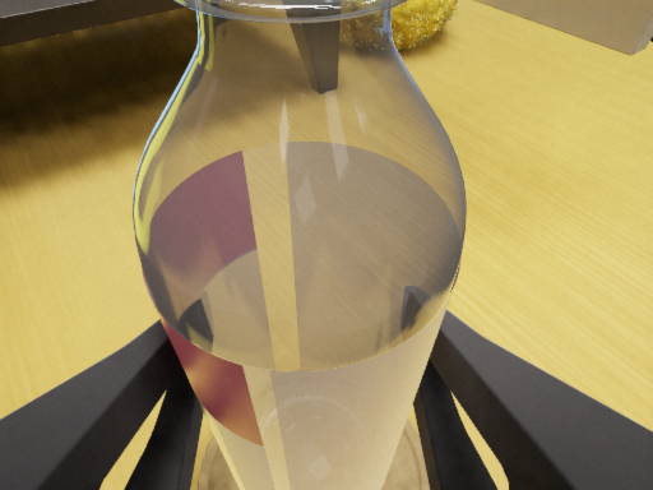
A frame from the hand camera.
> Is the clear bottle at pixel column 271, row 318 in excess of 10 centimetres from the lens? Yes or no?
No.
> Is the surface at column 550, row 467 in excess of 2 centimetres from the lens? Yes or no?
Yes.
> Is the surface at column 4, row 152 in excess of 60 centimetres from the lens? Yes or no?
No.
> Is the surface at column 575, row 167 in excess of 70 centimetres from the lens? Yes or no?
No.
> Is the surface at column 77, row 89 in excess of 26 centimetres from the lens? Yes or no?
Yes.
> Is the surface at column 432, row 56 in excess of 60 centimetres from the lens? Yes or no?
No.
